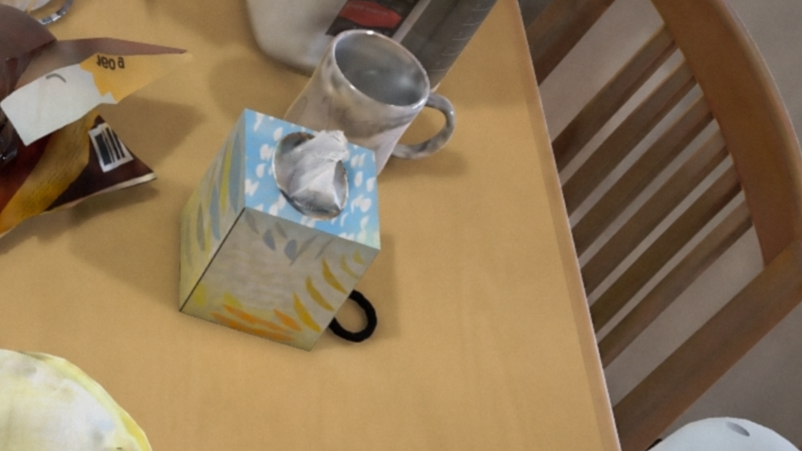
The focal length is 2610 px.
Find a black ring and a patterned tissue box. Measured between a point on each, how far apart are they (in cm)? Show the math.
Black ring: at (339, 329), depth ~ 211.0 cm
Patterned tissue box: at (267, 200), depth ~ 199.1 cm
Gap across the image ~ 12.2 cm
Depth gap = 211.0 - 199.1 = 11.9 cm
Straight-line distance = sqrt(gap across the image**2 + depth gap**2) = sqrt(12.2**2 + 11.9**2) = 17.0 cm
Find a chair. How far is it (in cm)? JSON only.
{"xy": [790, 230], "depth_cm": 233.5}
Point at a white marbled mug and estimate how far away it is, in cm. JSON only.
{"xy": [341, 94], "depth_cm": 218.2}
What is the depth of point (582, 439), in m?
2.16
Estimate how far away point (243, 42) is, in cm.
232.4
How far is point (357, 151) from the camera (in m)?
2.08
